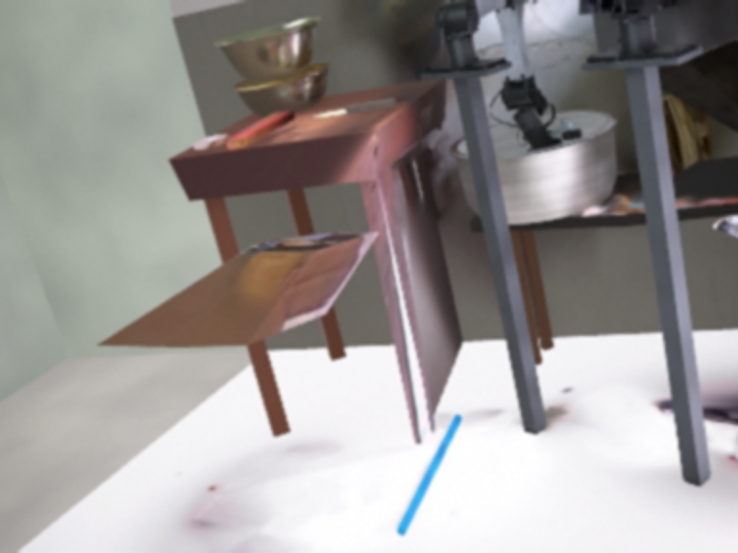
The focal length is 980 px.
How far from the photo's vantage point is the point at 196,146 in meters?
2.533

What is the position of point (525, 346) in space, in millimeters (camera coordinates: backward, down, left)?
(-2395, 171, -382)

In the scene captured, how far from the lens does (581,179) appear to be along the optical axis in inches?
93.53

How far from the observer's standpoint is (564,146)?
91.37 inches

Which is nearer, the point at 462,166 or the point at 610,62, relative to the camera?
the point at 610,62

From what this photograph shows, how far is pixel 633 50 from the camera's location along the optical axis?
1.801 m

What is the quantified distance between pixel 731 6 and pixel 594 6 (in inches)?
11.35

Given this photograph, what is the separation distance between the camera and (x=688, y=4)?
6.765 ft

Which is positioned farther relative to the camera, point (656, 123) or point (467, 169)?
point (467, 169)

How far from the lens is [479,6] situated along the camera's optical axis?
2210 millimetres

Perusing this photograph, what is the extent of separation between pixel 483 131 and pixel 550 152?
0.690 ft

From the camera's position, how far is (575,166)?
235.8 centimetres

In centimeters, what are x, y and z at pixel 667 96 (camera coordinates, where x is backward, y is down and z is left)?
(-250.9, -45.8, -76.1)

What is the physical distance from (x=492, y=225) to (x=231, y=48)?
89.9 cm

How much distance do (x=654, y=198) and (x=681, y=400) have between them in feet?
1.461

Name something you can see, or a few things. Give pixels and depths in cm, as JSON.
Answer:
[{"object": "long red block", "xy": [273, 120], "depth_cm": 256.0}, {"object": "blue pole", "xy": [446, 442], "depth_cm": 248.8}]

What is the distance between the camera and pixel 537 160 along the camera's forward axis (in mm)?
2341

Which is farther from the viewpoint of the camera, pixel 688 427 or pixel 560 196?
pixel 560 196
